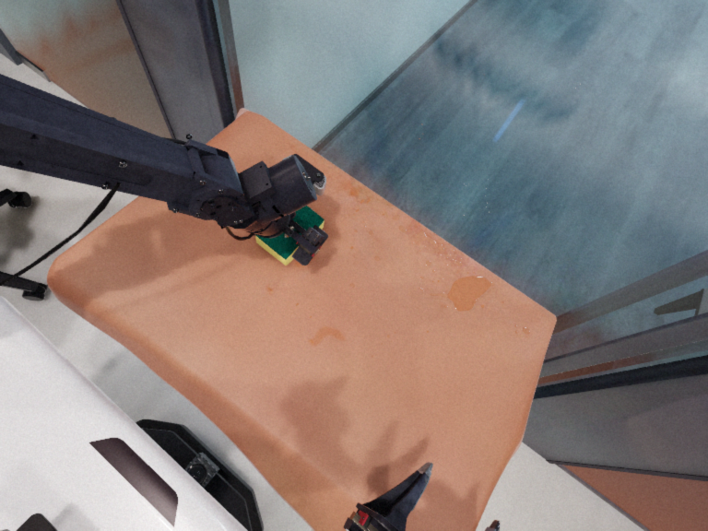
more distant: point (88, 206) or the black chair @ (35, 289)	Point (88, 206)
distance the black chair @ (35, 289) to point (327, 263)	42.1 in
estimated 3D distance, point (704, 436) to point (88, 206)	71.7 in
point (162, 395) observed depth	46.3 in
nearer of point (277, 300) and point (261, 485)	Point (277, 300)
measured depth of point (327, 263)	26.6 in
